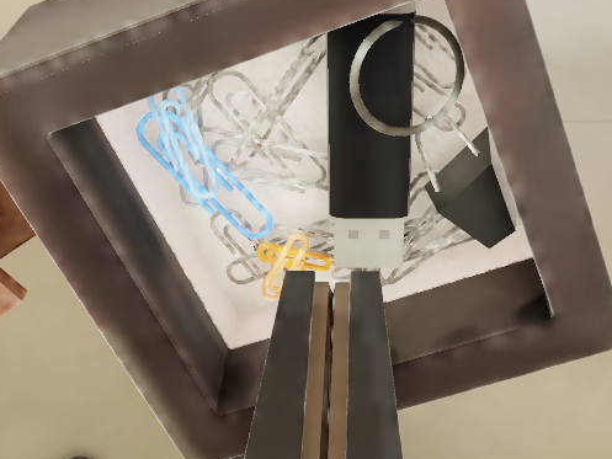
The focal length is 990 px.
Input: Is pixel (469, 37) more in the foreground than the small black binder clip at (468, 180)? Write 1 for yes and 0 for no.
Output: 1
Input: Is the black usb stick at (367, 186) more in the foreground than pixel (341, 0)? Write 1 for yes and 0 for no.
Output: 0
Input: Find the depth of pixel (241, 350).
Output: Roughly 18.7 cm.
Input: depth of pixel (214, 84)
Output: About 17.2 cm from the camera.
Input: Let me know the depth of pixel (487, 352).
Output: Pixel (487, 352) sits about 16.2 cm away.
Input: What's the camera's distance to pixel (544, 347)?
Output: Estimated at 16.1 cm.
